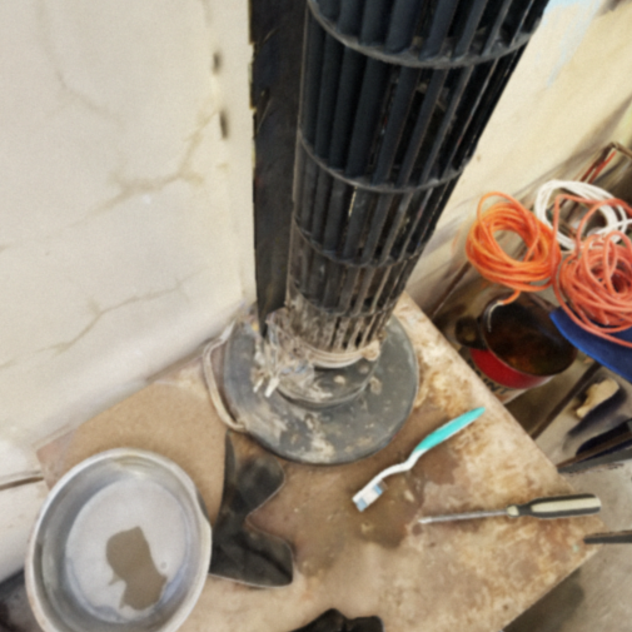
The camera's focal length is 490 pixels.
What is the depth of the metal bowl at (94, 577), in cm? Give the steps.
Physical size: about 18.7 cm
Edge pixels: (36, 514), (198, 595)
Apparent size = sqrt((198 - 36)^2 + (595 - 514)^2) = 181 px
Distance from the camera = focal length * physical size / apparent size = 490 * 18.7 / 181 = 50.6 cm
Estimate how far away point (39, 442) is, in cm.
70.4
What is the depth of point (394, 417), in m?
0.561
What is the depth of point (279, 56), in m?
0.285
